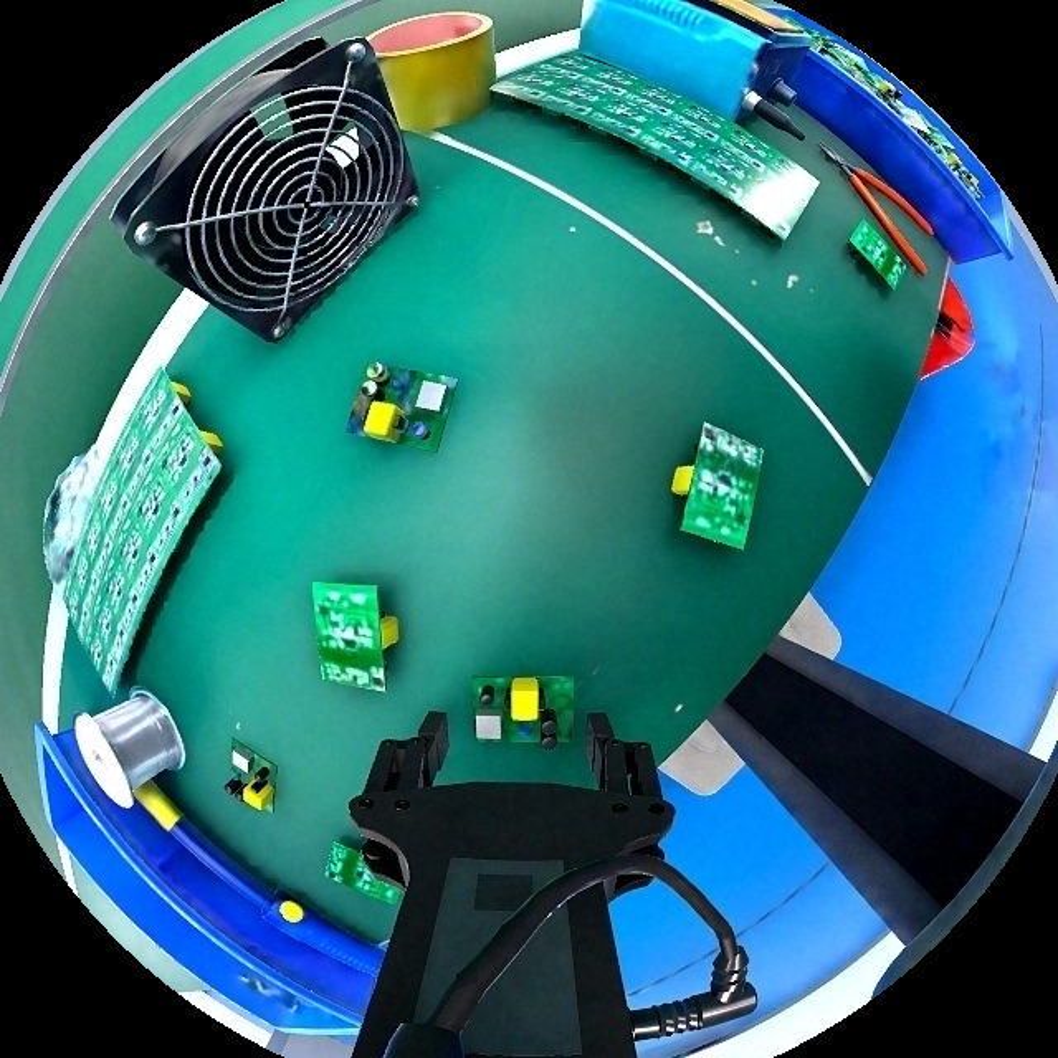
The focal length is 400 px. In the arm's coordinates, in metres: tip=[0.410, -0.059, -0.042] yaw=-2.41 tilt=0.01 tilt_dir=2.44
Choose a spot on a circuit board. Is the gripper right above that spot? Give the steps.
Circuit board: at (523, 706)
Going straight down, the gripper lands at: (517, 711)
Offset right in the picture: about 0.003 m
Offset up in the picture: about 0.011 m
Picture right, in the arm's axes = (cos(yaw), sin(yaw)) = (cos(-2.41), sin(-2.41)) = (-0.744, -0.668)
Picture up, in the arm's axes = (-sin(yaw), cos(yaw)) = (0.668, -0.744)
Move = offset right * picture right + offset up * picture up = 0.003 * (-0.744, -0.668) + 0.011 * (0.668, -0.744) = (0.005, -0.010) m
Target = tip + move = (0.410, -0.059) + (0.005, -0.010) = (0.415, -0.069) m
Distance to move = sqrt(0.005^2 + (-0.010)^2) = 0.011 m
Lined up (within 0.02 m)? 0.011 < 0.02, so yes
